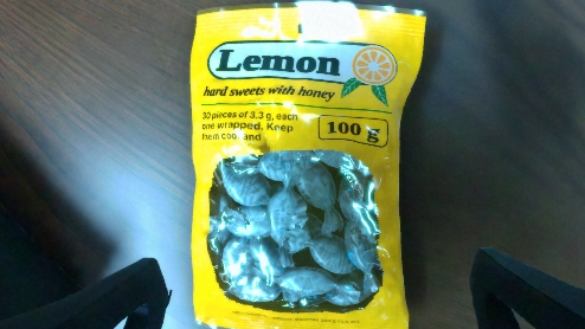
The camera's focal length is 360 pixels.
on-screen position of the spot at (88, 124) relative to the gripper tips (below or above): Above.
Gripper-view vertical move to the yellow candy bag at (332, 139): Up.
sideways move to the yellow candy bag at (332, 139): Right 0.7 centimetres.
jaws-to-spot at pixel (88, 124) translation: Left 13.3 centimetres, up 0.8 centimetres, forward 10.2 centimetres.
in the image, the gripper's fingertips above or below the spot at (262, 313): Above.
